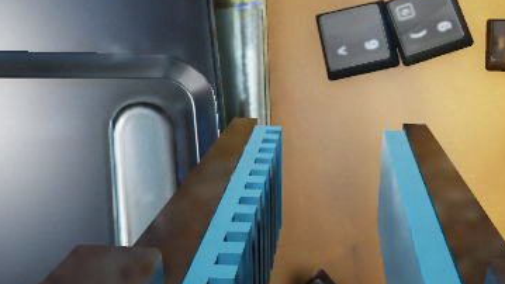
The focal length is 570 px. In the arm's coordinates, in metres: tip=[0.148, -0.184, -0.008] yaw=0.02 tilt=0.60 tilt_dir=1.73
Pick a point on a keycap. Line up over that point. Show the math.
Keycap: at (417, 38)
Where the gripper would land: (346, 216)
Offset right in the picture ~ 0.016 m
Offset up in the picture ~ 0.044 m
Picture right, in the arm's axes = (cos(yaw), sin(yaw)) = (cos(0.02), sin(0.02)) = (1.000, 0.020)
Picture up, in the arm's axes = (-sin(yaw), cos(yaw)) = (-0.020, 1.000)
Move = offset right * picture right + offset up * picture up = 0.016 * (1.000, 0.020) + 0.044 * (-0.020, 1.000) = (0.015, 0.044) m
Target = tip + move = (0.148, -0.184) + (0.015, 0.044) = (0.163, -0.140) m
Distance to move = sqrt(0.015**2 + 0.044**2) = 0.046 m
Already lined up (within 0.02 m)? 0.046 >= 0.02, so no
